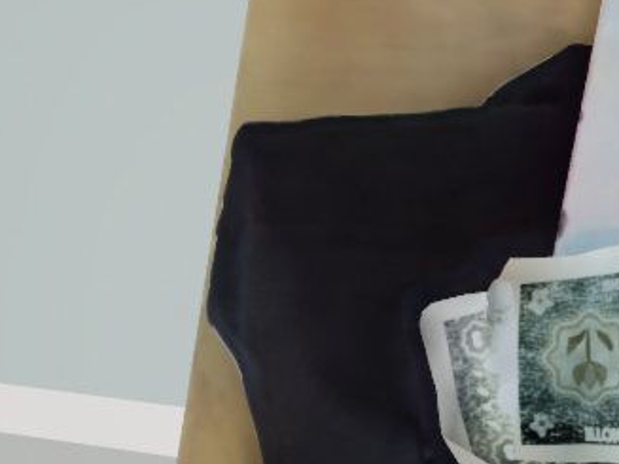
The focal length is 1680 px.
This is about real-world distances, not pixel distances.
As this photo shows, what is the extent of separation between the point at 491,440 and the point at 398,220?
7.8cm

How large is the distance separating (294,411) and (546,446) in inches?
3.49

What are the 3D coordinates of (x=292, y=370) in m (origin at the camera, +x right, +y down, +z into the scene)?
(-0.005, 0.045, 0.545)

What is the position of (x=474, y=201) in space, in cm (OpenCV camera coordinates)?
(5.4, -1.0, 54.7)

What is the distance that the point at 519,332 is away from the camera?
1.715 ft

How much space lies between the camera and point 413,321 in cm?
54.3

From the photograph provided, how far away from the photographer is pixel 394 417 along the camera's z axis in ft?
1.754

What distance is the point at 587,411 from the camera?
0.505 meters

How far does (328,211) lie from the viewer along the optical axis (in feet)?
1.785

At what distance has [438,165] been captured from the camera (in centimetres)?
54.7

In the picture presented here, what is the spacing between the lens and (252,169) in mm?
548

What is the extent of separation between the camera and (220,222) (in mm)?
559

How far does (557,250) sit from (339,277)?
70 mm
